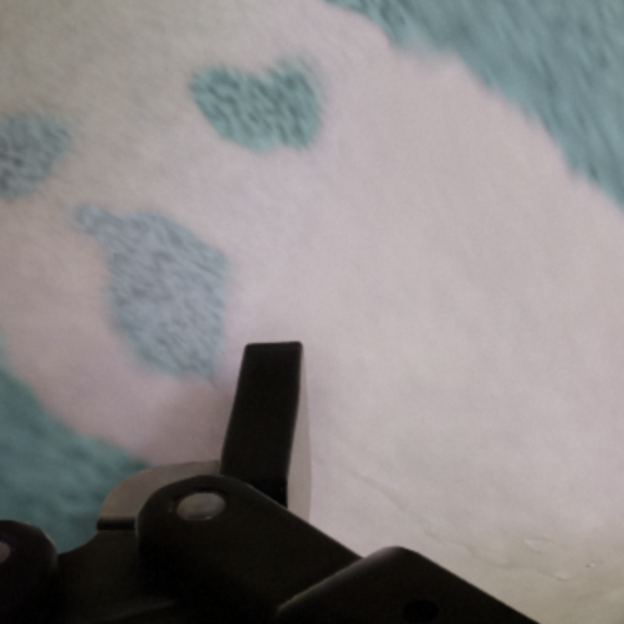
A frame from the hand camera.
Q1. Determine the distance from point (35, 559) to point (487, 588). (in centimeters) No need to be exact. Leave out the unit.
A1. 9

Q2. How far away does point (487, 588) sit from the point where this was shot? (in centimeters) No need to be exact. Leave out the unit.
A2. 18

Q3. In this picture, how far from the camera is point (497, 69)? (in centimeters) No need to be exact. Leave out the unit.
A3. 22

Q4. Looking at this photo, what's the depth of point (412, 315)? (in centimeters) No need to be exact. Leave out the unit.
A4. 18

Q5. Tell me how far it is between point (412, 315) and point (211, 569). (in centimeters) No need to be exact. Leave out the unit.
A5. 8

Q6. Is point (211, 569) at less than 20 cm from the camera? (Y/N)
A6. Y.

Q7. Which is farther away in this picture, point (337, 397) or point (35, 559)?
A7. point (337, 397)

